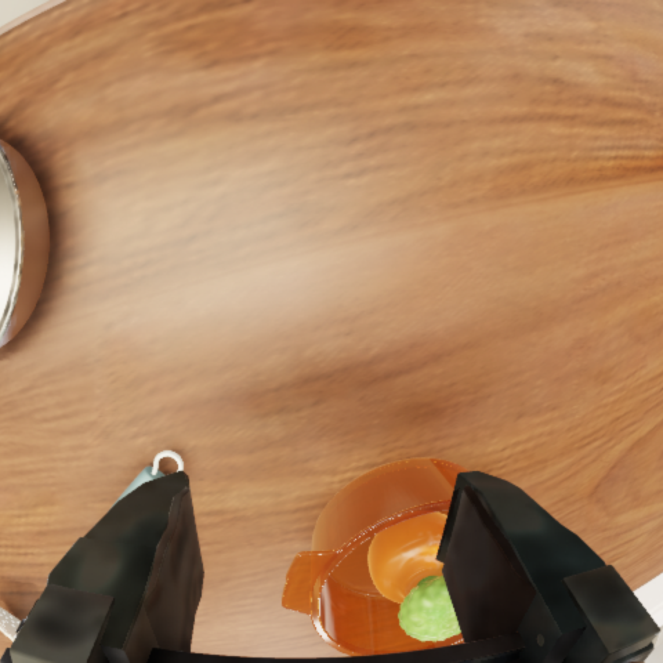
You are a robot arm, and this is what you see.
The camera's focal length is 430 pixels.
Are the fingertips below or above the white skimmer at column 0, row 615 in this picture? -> above
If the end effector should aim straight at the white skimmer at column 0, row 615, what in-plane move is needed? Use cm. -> 16.6cm left; 12.9cm down
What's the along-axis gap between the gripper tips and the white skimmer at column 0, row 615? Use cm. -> 4.0cm
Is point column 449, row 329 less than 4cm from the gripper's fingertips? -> no
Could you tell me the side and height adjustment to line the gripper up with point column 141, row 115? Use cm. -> 5.9cm left; 9.8cm up
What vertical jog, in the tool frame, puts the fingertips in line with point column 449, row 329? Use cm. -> 2.2cm up
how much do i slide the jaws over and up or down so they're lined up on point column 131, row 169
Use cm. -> 6.2cm left; 7.9cm up
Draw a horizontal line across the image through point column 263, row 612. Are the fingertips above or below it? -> above
